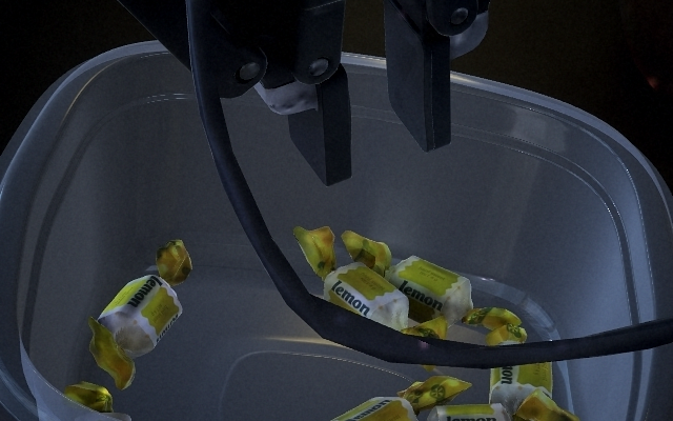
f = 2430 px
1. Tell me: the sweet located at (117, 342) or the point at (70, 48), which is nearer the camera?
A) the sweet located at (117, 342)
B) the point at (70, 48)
A
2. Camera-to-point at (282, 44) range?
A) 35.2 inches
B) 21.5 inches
B
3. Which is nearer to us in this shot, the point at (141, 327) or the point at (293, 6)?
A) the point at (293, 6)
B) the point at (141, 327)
A
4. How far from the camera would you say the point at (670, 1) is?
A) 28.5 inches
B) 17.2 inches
A
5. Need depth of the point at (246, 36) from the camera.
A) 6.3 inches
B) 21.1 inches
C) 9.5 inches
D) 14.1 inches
B
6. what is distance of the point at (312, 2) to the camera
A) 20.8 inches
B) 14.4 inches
A
